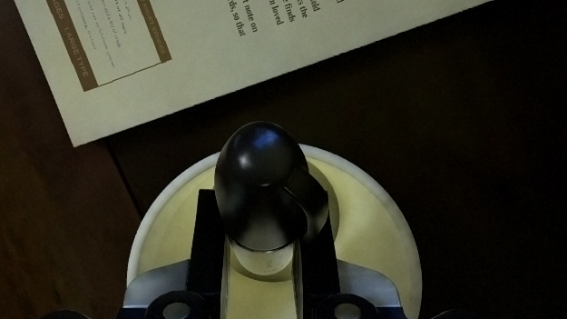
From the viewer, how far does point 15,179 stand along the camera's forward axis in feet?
1.031

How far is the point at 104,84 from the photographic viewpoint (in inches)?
11.02

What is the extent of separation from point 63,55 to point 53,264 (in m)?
0.104

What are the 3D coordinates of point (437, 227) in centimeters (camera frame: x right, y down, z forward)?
(7.1, 3.2, 31.4)

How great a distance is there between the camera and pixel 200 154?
30.8 centimetres

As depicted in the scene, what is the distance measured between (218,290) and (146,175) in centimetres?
18.6

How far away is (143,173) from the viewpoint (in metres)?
0.308

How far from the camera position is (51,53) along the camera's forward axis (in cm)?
27.7

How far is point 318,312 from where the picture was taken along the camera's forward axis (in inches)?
4.84

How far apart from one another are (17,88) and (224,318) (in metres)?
0.208

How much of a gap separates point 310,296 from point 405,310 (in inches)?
3.32

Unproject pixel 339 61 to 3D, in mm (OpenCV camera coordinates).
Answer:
(25, -44, 304)

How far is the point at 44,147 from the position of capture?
1.017ft

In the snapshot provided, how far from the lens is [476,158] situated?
31.1 centimetres

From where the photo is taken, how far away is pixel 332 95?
0.306m

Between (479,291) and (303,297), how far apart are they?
0.210m

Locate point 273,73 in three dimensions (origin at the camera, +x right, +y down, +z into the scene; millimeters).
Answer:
(-4, -36, 282)

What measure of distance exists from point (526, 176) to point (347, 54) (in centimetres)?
9.9
